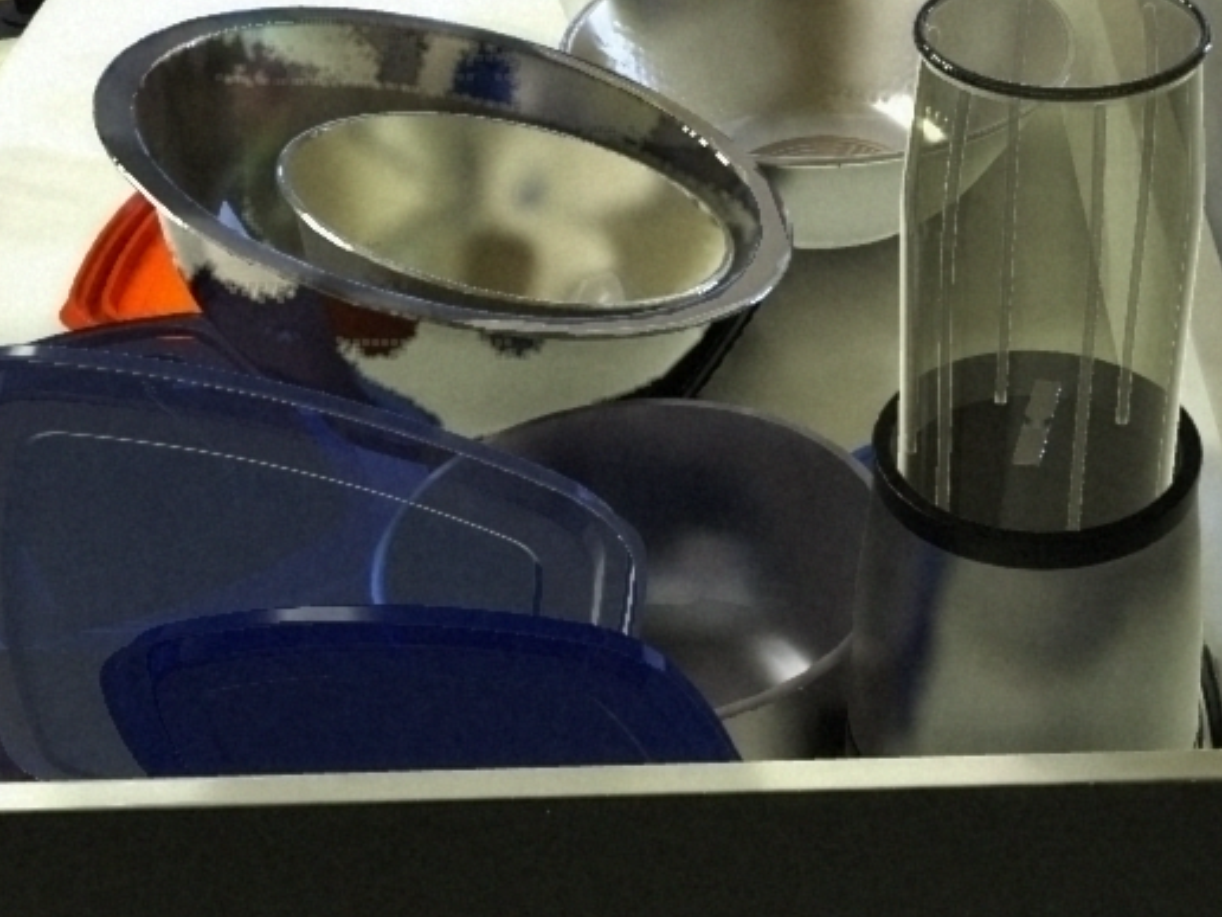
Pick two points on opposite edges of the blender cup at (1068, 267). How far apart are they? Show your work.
Physical size ≈ 7.8 cm
Edge pixels: (900, 264), (1195, 270)
Apparent size = √((1195 − 900)² + (270 − 264)²) = 295 px
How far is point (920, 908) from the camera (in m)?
0.578
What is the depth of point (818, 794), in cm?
54.3
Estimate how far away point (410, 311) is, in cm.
68.1
